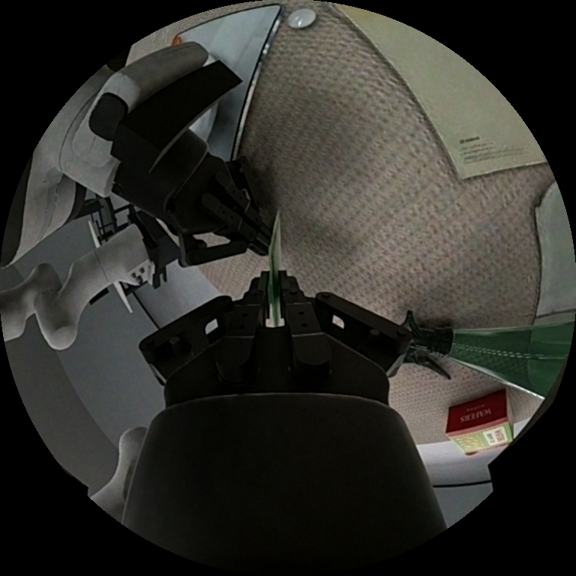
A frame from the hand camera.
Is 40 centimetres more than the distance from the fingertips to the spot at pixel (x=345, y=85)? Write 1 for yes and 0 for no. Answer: 1
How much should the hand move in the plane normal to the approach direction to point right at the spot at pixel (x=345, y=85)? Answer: Right by 5.9 centimetres, then up by 17.2 centimetres.
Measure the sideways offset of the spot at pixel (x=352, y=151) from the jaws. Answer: Right by 6.6 centimetres.
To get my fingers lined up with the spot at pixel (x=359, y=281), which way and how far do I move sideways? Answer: Right by 8.6 centimetres.
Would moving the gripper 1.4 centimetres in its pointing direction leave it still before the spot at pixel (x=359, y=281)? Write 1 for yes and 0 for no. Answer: 1
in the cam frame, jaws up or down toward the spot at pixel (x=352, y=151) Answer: Up.
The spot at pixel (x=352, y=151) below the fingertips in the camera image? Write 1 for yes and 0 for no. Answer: 0.
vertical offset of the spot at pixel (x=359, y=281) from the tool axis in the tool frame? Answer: Down by 1.3 centimetres.
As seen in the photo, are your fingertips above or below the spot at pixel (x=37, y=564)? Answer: Above.
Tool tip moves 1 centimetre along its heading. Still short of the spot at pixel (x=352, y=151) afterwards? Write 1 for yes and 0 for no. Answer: 1
